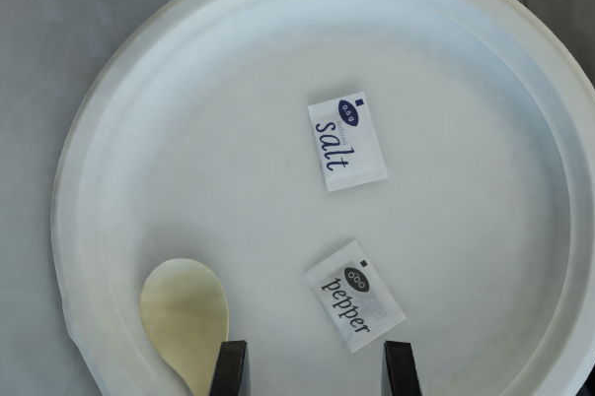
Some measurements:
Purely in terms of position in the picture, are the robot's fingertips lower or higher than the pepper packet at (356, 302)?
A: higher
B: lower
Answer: B: lower
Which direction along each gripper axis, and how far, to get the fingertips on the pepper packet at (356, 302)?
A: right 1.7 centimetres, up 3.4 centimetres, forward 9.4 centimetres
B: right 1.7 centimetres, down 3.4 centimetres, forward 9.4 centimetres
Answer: B: right 1.7 centimetres, down 3.4 centimetres, forward 9.4 centimetres
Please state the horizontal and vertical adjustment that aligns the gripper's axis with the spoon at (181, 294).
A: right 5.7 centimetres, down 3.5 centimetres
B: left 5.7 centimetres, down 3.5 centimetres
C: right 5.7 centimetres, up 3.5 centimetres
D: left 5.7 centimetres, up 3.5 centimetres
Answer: B: left 5.7 centimetres, down 3.5 centimetres
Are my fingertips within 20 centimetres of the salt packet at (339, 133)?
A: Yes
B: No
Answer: A: Yes
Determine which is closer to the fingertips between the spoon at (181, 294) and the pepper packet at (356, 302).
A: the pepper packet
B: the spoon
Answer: A: the pepper packet
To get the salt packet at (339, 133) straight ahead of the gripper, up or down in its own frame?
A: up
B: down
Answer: A: up
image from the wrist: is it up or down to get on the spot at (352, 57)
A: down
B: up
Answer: B: up
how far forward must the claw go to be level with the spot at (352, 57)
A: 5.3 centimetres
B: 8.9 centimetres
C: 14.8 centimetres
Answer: C: 14.8 centimetres
